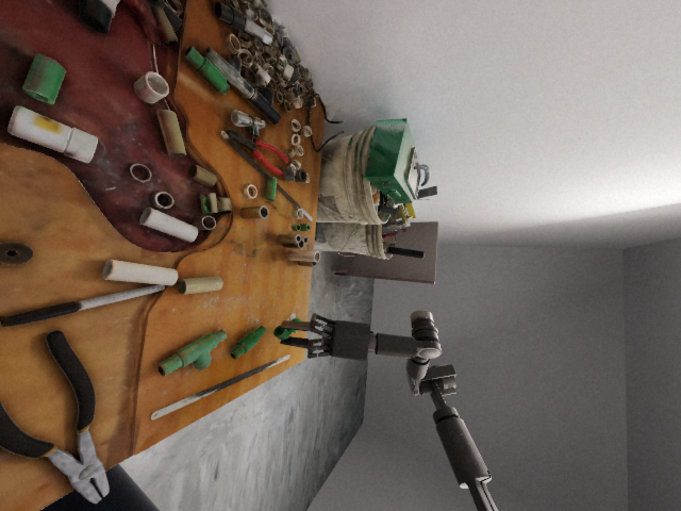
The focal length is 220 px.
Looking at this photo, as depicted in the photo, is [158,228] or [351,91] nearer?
[158,228]

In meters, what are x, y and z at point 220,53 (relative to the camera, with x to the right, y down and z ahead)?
(-0.216, -0.364, 0.394)

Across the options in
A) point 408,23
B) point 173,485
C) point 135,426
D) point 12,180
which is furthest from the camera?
point 173,485

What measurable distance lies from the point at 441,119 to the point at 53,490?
1101 mm

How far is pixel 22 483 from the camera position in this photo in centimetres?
23.1

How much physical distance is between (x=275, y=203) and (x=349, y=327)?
0.339 meters

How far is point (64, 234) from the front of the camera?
249 millimetres

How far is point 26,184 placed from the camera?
22.5 centimetres

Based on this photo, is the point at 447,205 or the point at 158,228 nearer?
the point at 158,228

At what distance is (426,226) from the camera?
6.534 ft

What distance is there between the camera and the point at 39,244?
0.234 m

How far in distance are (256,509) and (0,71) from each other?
2346 mm

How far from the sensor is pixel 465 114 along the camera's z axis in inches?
27.77

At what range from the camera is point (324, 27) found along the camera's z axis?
493mm

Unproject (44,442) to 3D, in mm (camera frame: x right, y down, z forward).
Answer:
(-322, 203, 237)

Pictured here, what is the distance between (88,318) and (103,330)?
0.074 ft

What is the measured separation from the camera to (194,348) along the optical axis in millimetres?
352

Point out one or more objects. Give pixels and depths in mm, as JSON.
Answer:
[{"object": "black handled pliers", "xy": [87, 406], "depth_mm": 262}, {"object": "green toolbox", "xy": [392, 150], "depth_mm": 568}, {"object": "green tee fitting", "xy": [196, 357], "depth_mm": 352}, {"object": "white pipe", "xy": [172, 225], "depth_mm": 330}, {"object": "red handled pliers", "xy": [249, 145], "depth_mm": 443}]
